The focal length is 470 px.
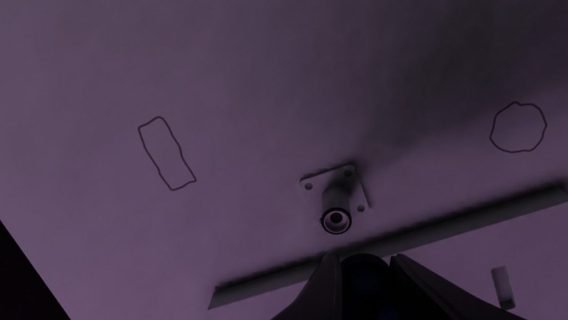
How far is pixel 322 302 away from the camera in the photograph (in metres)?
0.063

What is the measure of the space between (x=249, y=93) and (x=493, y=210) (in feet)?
0.266

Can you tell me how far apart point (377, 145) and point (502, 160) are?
0.038m

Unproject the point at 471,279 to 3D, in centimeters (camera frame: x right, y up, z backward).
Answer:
(5.8, -3.7, -14.0)

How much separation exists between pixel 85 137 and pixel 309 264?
3.06 inches

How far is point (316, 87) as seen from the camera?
0.130 meters

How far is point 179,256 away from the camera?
15.4 centimetres

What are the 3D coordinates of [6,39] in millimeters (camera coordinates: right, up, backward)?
(-74, 32, -132)

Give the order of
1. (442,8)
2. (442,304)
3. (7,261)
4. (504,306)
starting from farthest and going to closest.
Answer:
(7,261) → (504,306) → (442,8) → (442,304)

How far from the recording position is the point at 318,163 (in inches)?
5.45

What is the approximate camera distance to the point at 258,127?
0.444 feet

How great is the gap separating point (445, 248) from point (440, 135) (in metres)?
0.034

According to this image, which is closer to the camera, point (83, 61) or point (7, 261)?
point (83, 61)

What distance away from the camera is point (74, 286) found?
0.530 ft

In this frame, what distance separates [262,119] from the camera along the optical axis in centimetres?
13.4

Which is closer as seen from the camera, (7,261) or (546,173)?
(546,173)

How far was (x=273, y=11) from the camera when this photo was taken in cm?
12.3

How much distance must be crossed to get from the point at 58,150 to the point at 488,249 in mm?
131

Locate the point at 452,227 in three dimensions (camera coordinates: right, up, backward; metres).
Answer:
(0.051, -0.020, -0.138)

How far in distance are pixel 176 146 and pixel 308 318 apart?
9.3cm

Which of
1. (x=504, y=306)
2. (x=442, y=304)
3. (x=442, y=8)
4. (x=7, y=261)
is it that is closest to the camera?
(x=442, y=304)

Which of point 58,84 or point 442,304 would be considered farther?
point 58,84

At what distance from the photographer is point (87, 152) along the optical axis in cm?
14.3
